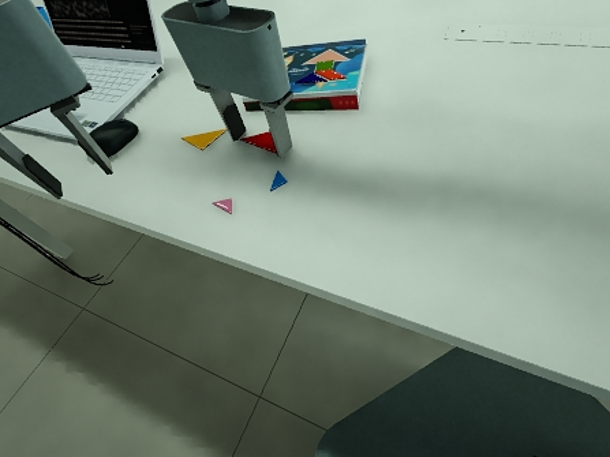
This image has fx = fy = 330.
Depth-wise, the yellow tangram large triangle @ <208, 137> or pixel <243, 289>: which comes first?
The yellow tangram large triangle @ <208, 137> sits closer.
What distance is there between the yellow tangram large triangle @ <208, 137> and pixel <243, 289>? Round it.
Straight line: 77 cm.
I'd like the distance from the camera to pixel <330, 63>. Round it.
I'd estimate 58 cm.
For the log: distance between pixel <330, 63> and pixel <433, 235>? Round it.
My estimate is 37 cm.
